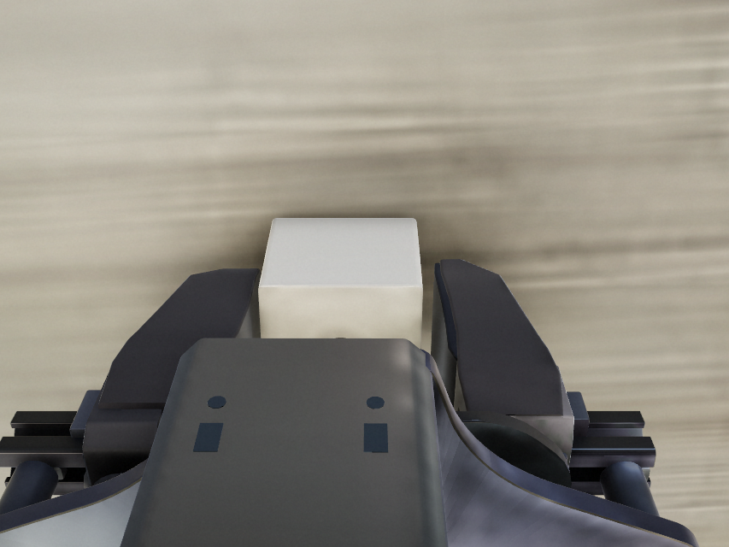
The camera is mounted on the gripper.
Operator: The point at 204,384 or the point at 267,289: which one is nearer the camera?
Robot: point at 204,384
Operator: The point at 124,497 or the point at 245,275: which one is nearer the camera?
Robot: point at 124,497
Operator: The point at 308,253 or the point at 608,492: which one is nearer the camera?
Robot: point at 608,492
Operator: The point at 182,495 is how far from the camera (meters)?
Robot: 0.077
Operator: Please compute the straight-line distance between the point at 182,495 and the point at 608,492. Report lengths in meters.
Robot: 0.072
